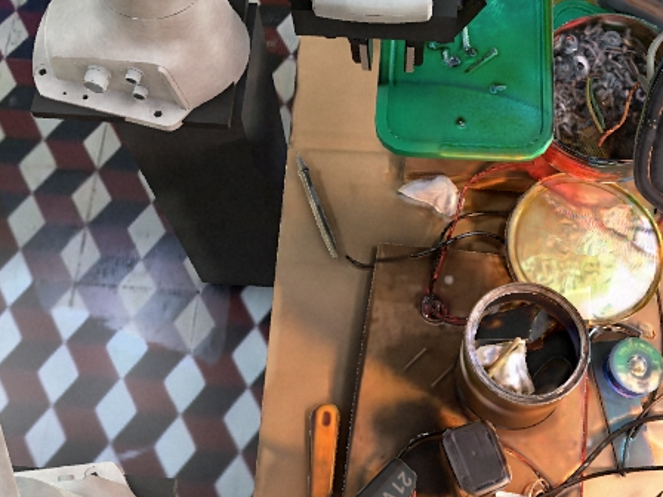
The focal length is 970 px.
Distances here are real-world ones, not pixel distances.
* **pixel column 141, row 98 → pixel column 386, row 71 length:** 13 inches
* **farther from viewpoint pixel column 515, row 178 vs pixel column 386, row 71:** pixel column 515, row 178
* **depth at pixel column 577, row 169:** 33 inches
